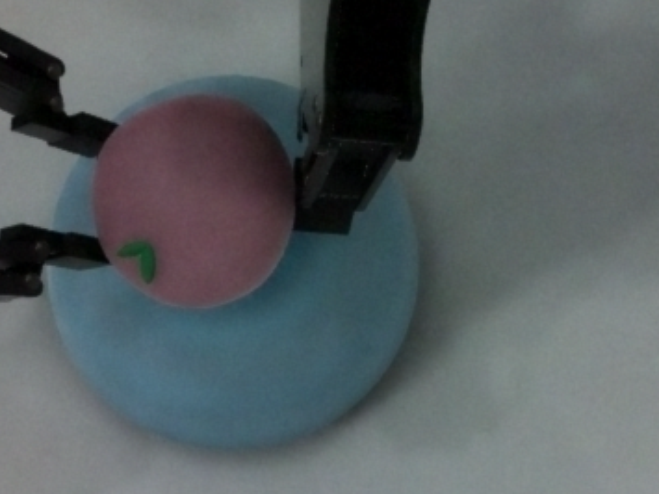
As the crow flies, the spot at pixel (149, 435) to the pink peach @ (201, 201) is 0.156 metres.
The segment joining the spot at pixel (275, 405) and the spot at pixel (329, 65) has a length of 0.160 metres.
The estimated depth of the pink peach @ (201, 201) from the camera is 0.318 metres.
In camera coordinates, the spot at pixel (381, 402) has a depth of 0.448 metres.
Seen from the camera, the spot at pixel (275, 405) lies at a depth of 0.403 metres.
